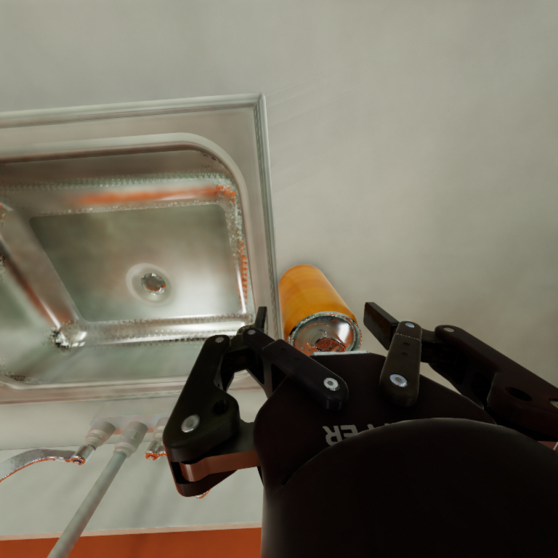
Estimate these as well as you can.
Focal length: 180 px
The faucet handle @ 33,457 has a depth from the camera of 25 centimeters.
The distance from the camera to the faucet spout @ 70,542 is 19 centimeters.
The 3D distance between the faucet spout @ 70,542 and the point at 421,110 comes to 55 centimeters.
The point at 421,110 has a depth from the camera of 16 centimeters.
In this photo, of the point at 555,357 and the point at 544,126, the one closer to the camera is the point at 544,126.
